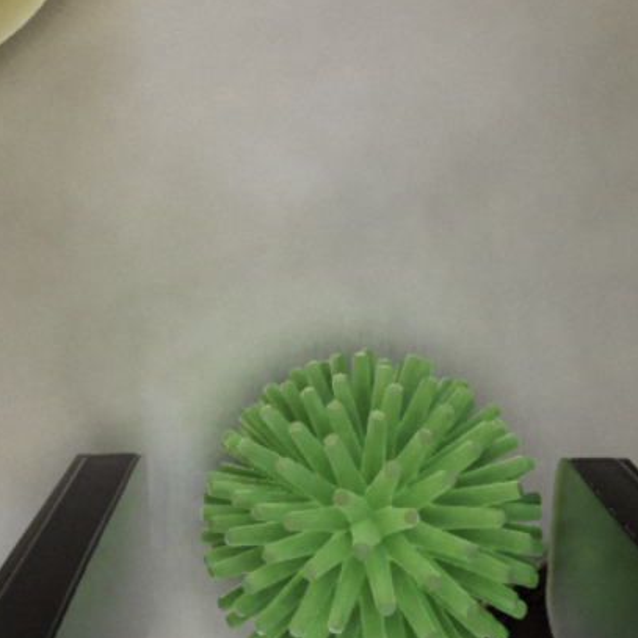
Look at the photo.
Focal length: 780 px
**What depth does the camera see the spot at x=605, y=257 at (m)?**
About 0.113 meters from the camera.

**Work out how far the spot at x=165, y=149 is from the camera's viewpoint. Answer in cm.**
The spot at x=165, y=149 sits about 9.3 centimeters away.

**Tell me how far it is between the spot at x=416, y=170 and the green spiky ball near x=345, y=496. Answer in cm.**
Looks like 4.7 centimeters.

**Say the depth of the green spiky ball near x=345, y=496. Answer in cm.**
Its depth is about 7.4 centimeters.

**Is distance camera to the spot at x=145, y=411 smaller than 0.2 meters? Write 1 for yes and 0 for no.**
1

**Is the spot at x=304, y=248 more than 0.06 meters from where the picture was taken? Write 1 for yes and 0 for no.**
1

